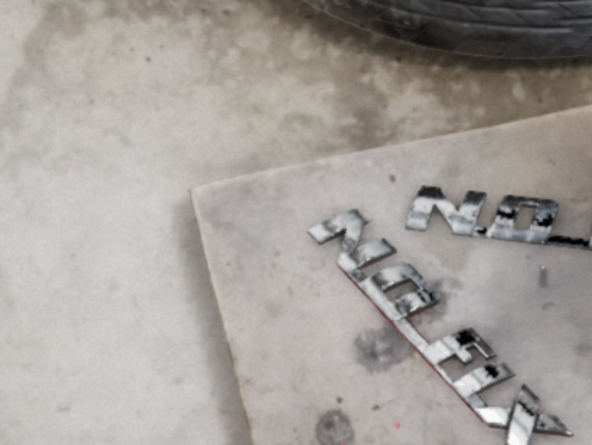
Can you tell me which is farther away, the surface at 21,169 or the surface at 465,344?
The surface at 21,169
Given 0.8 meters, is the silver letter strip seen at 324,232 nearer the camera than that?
No
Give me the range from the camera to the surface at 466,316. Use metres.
1.12 meters
